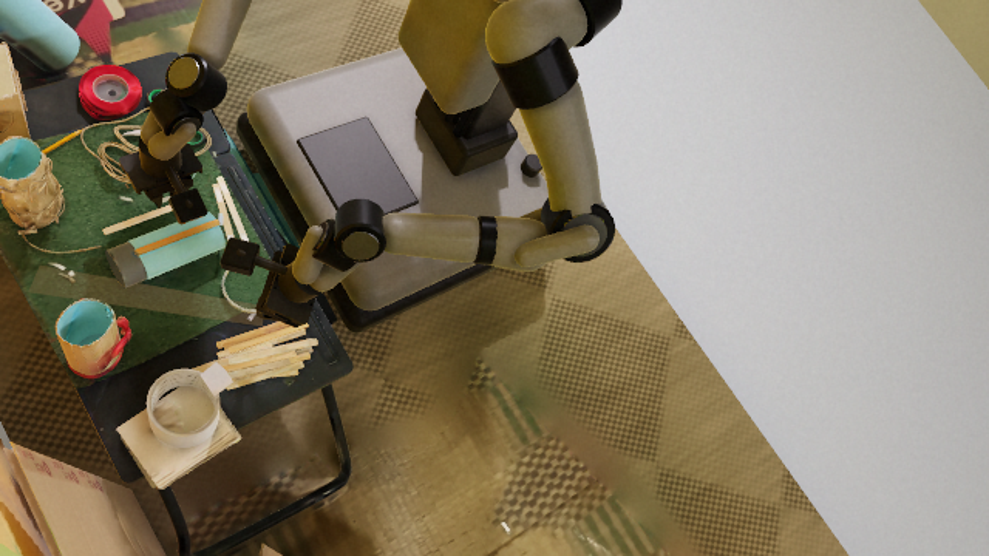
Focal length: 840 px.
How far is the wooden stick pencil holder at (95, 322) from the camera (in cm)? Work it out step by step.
Real size ≈ 9.9 cm
Edge pixels: (66, 361), (114, 313)
Size in the image = √((114 − 66)² + (361 − 313)²) = 68 px
Distance from the camera = focal length × real size ÷ size in the image = 840 × 9.9 ÷ 68 = 122.3 cm
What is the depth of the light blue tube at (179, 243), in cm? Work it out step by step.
Real size ≈ 17.4 cm
Edge pixels: (113, 270), (220, 227)
Size in the image = √((220 − 113)² + (270 − 227)²) = 115 px
Distance from the camera = focal length × real size ÷ size in the image = 840 × 17.4 ÷ 115 = 127.1 cm
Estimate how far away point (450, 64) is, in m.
1.240
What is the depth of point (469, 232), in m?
1.071
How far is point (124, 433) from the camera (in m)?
1.180
